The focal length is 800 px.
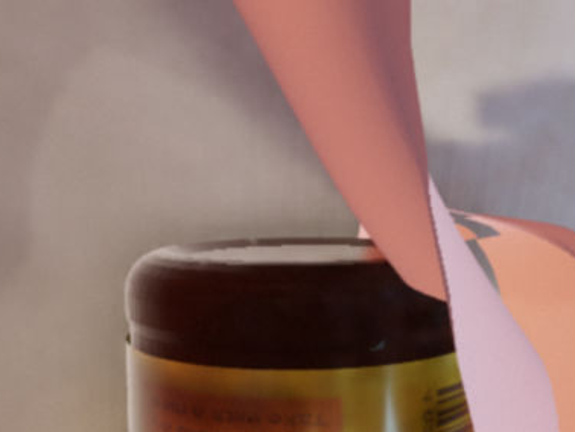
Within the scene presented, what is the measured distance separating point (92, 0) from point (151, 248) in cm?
4.0

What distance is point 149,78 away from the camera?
13.2cm

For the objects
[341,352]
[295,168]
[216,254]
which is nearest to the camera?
[341,352]

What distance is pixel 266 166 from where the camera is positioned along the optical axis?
0.135 metres

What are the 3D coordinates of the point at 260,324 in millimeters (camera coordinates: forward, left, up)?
(87, 3, -12)

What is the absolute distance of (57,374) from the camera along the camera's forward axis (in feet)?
0.432

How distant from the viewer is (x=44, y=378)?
0.131m

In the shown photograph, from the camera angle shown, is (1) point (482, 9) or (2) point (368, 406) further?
(1) point (482, 9)

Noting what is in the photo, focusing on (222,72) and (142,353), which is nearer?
(142,353)

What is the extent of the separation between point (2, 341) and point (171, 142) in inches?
1.64

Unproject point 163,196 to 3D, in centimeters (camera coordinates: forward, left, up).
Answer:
(13.3, 2.0, 0.3)

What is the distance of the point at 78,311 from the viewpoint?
0.132m

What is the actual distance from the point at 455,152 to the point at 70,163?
65 millimetres

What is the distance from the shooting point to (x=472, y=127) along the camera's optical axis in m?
0.140

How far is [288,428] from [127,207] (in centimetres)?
5.8

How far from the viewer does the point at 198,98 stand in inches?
5.23

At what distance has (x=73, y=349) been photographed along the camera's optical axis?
13.2 cm

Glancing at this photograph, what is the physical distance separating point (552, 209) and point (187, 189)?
66mm

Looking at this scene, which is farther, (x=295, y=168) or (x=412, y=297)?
(x=295, y=168)

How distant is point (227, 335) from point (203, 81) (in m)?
0.057

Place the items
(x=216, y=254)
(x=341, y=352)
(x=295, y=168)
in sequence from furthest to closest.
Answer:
(x=295, y=168), (x=216, y=254), (x=341, y=352)

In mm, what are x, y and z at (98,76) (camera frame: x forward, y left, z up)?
(131, 30, 22)

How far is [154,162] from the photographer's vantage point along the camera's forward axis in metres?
0.132
